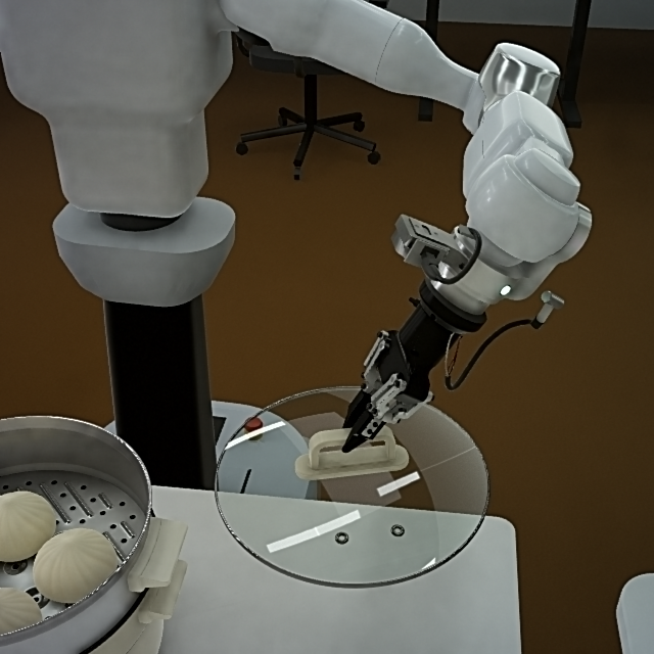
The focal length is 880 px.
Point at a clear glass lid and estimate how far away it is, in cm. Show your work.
Pixel: (369, 512)
Opposite edges: (219, 456), (483, 521)
Size in the image = √((483 - 219)² + (521 - 456)²) = 272 px
Real size ≈ 28.2 cm
Depth = focal length · real size / size in the image = 880 · 28.2 / 272 = 91.2 cm
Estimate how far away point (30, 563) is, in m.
0.93
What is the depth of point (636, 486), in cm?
225.2
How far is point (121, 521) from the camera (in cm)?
97.8
